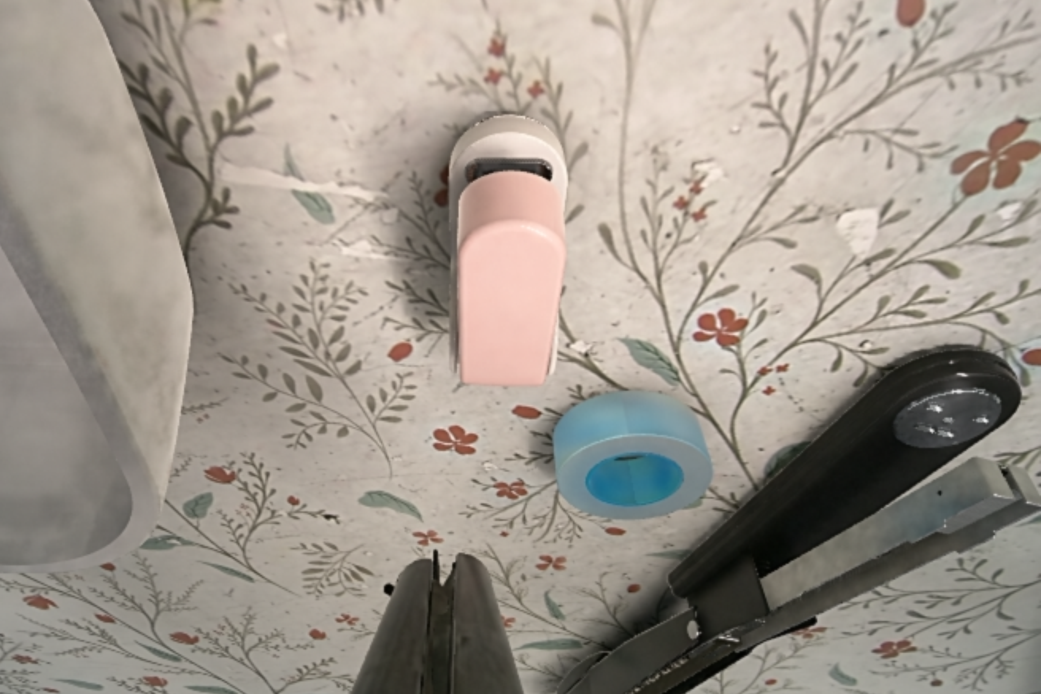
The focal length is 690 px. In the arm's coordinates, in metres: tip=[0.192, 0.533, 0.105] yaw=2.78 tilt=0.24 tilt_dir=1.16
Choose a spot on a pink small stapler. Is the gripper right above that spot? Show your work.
Pink small stapler: at (522, 296)
Going straight down, the gripper lands at: (459, 217)
Gap right in the picture ≈ 0.013 m
Gap up in the picture ≈ 0.002 m
Picture right, in the arm's axes = (cos(yaw), sin(yaw)) = (cos(2.78), sin(2.78)) = (-0.935, 0.354)
Picture up, in the arm's axes = (-sin(yaw), cos(yaw)) = (-0.354, -0.935)
Move = gap right × picture right + gap up × picture up = 0.013 × (-0.935, 0.354) + 0.002 × (-0.354, -0.935) = (-0.013, 0.003) m
New position = tip + move = (0.192, 0.533) + (-0.013, 0.003) = (0.179, 0.536) m
Length of the move = √((-0.013)² + 0.003²) = 0.013 m
Lined up (within 0.02 m)? 0.013 < 0.02, so yes
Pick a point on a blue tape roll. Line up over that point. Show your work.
Blue tape roll: at (630, 432)
Going straight down, the gripper lands at: (459, 217)
Gap right in the picture ≈ 0.052 m
Gap up in the picture ≈ -0.073 m
Picture right, in the arm's axes = (cos(yaw), sin(yaw)) = (cos(2.78), sin(2.78)) = (-0.935, 0.354)
Picture up, in the arm's axes = (-sin(yaw), cos(yaw)) = (-0.354, -0.935)
Move = gap right × picture right + gap up × picture up = 0.052 × (-0.935, 0.354) + (-0.073) × (-0.354, -0.935) = (-0.023, 0.087) m
New position = tip + move = (0.192, 0.533) + (-0.023, 0.087) = (0.169, 0.620) m
Length of the move = √((-0.023)² + 0.087²) = 0.090 m
Lined up before moving (within 0.02 m)? 0.090 ≥ 0.02, so no
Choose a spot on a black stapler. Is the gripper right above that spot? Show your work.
Black stapler: at (751, 570)
Going straight down, the gripper lands at: (459, 217)
Gap right in the picture ≈ 0.109 m
Gap up in the picture ≈ -0.150 m
Picture right, in the arm's axes = (cos(yaw), sin(yaw)) = (cos(2.78), sin(2.78)) = (-0.935, 0.354)
Picture up, in the arm's axes = (-sin(yaw), cos(yaw)) = (-0.354, -0.935)
Move = gap right × picture right + gap up × picture up = 0.109 × (-0.935, 0.354) + (-0.150) × (-0.354, -0.935) = (-0.049, 0.179) m
New position = tip + move = (0.192, 0.533) + (-0.049, 0.179) = (0.143, 0.712) m
Length of the move = √((-0.049)² + 0.179²) = 0.186 m
Lined up (within 0.02 m)? 0.186 ≥ 0.02, so no
